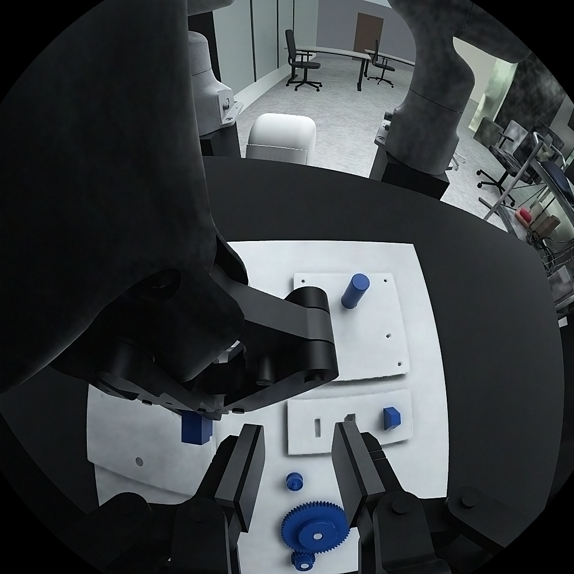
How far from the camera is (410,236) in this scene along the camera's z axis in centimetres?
28.6

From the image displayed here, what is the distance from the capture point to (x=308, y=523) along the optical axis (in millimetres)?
125

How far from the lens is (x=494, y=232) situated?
0.992ft

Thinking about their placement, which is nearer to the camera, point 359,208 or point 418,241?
point 418,241

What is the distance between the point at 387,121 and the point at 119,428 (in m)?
0.749

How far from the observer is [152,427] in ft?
0.535

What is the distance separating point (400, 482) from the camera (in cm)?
15.1

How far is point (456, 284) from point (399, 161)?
27.2 cm

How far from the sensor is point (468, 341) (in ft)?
0.720

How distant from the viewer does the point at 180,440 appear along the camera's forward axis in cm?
16.0

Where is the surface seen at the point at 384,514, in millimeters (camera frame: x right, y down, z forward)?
(23, 53, 33)

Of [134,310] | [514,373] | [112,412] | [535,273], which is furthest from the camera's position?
[535,273]

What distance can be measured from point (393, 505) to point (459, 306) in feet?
0.929

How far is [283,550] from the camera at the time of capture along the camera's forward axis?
12.0 cm

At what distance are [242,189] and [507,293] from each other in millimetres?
441

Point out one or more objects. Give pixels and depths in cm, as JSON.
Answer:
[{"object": "blue block", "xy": [389, 422], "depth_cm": 16.3}, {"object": "blue disc", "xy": [299, 523], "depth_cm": 13.0}, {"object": "cart", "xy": [514, 225], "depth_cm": 84.2}, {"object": "blue peg", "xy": [355, 291], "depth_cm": 19.2}]

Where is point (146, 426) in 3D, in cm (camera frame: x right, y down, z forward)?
(-13.1, 12.9, 16.3)

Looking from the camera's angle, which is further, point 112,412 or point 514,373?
point 514,373
